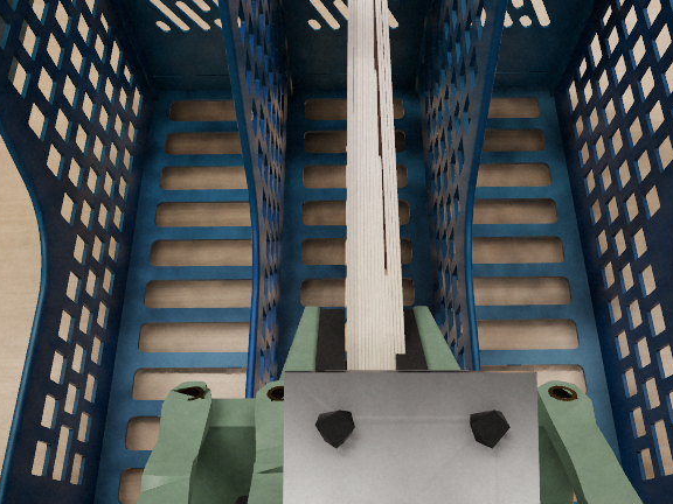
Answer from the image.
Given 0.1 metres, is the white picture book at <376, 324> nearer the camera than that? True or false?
False.
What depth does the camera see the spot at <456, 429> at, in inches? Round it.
Around 3 inches.
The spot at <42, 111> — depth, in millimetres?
Around 248 millimetres.
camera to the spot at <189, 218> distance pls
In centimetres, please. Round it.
Around 36 centimetres.
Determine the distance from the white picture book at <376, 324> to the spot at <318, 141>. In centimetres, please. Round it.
Around 23 centimetres.
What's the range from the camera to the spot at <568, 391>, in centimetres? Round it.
Around 14 centimetres.
